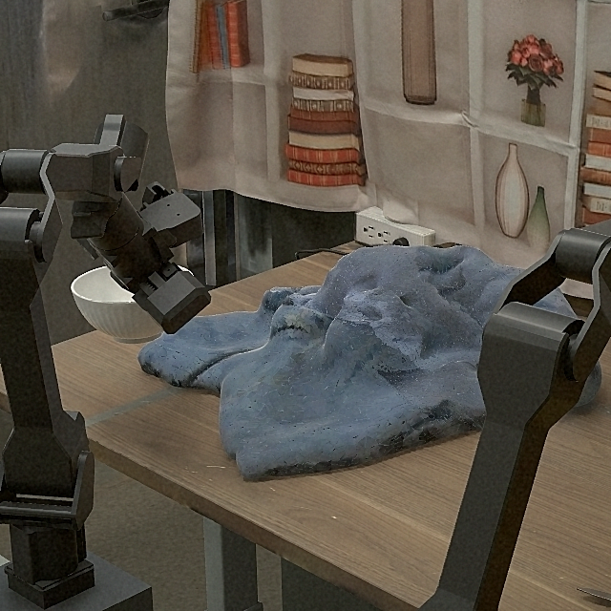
Which is the more faraway one, point column 418, row 234 or point column 96, row 224? Use a full sentence.
=> As for point column 418, row 234 and point column 96, row 224, the farther away is point column 418, row 234.
which of point column 4, row 497 and point column 281, row 390 does the camera see from farther away
Use a full sentence.
=> Given point column 4, row 497 and point column 281, row 390, the farther one from the lens is point column 281, row 390.
From this vantage point, how far off is point column 193, row 52? Use a full sentence.
=> The picture puts point column 193, row 52 at a depth of 2.74 m.
Which is nearer to the camera, would you say: point column 413, row 112 or point column 130, row 335? Use a full sentence.
=> Out of point column 413, row 112 and point column 130, row 335, closest to the camera is point column 130, row 335.
I need the actual distance from point column 418, row 234 to point column 193, row 52, not the on-screen one. Use a full sentence.
=> A string stretched from point column 418, row 234 to point column 193, row 52 would measure 0.49 m.
How long would a straight line from point column 96, row 224 to point column 413, row 112 be? Use a full sentence.
=> The distance separating point column 96, row 224 and point column 413, row 112 is roughly 0.77 m.
